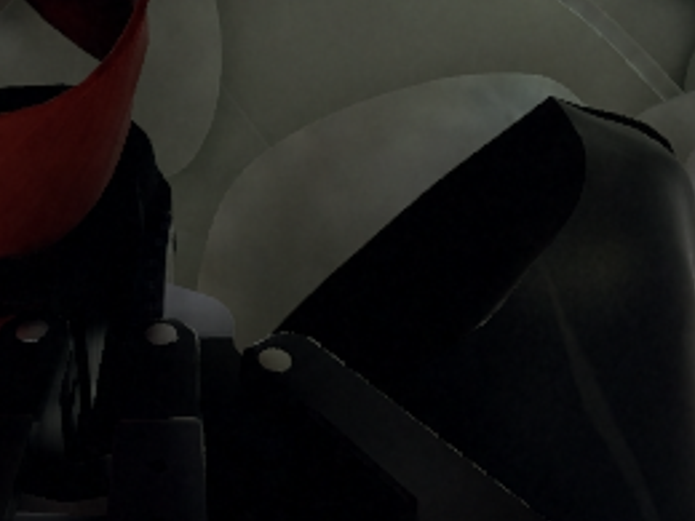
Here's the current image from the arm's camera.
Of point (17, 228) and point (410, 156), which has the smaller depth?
point (17, 228)
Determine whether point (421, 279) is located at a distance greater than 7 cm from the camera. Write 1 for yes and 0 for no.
1
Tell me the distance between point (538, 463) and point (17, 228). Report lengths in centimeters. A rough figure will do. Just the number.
9
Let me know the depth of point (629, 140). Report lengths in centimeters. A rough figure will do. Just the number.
21
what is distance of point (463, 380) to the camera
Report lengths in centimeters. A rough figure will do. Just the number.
15
